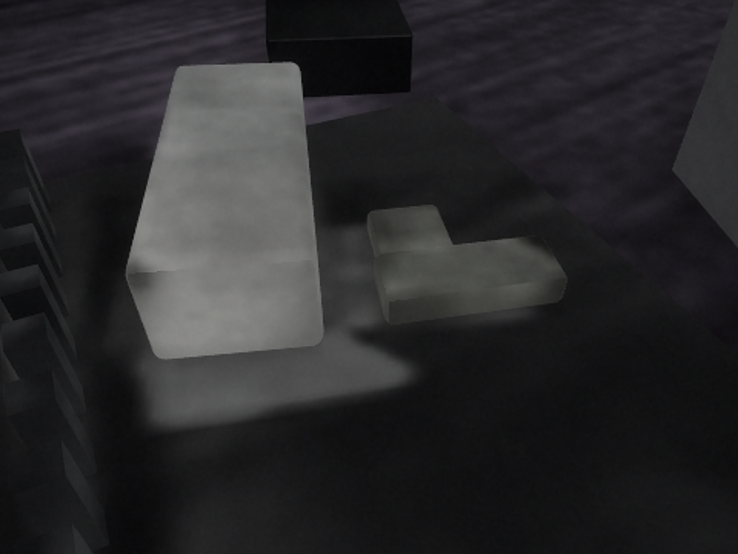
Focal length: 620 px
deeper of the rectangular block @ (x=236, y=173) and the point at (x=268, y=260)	the rectangular block @ (x=236, y=173)
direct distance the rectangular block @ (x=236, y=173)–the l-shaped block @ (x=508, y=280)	3.4 in
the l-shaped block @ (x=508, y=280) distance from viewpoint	7.1 in
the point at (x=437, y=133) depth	10.6 in
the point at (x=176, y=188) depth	7.0 in
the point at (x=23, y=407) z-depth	5.1 in
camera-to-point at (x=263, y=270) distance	6.1 in
